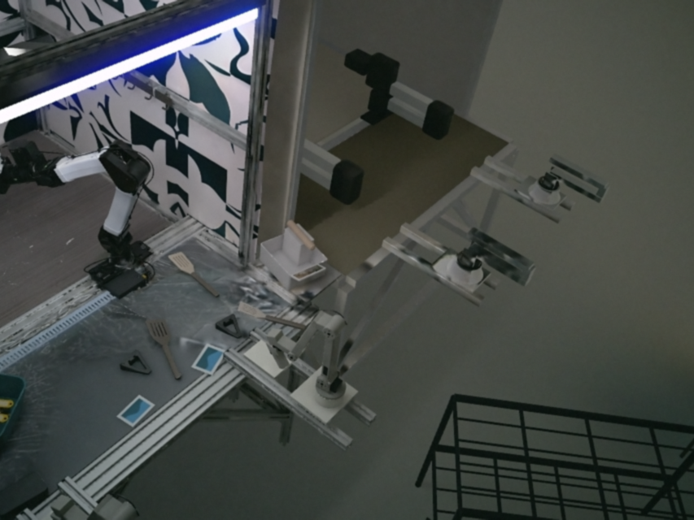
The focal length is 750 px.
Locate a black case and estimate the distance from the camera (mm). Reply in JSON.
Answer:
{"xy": [28, 487], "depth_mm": 1768}

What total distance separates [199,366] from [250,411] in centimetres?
38.4

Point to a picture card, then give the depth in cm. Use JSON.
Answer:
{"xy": [145, 406], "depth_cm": 199.7}

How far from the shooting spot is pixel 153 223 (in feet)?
8.238

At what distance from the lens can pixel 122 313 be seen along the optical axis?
2197mm

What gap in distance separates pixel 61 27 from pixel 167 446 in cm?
141.4

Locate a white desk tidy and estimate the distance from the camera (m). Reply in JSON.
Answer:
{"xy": [296, 272], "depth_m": 2.437}

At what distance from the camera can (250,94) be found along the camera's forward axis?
2001 millimetres

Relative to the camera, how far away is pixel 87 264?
233.8 cm

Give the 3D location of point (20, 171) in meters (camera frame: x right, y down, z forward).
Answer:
(-0.926, -0.252, 2.142)

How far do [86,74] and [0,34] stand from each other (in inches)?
49.30

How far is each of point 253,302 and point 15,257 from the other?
2.418ft

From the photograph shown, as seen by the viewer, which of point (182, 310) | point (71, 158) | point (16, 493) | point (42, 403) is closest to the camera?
point (16, 493)

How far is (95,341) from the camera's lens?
6.983 ft

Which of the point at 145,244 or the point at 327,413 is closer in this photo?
the point at 327,413

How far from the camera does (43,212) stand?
247.4 cm

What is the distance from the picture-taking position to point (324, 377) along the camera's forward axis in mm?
1957

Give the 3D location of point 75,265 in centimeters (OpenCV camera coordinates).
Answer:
(-83.9, 1.6, 232.8)

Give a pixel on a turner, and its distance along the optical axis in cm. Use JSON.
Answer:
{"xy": [245, 309], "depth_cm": 225.7}

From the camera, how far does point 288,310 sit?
232.4 cm

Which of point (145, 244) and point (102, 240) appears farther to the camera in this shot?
point (145, 244)
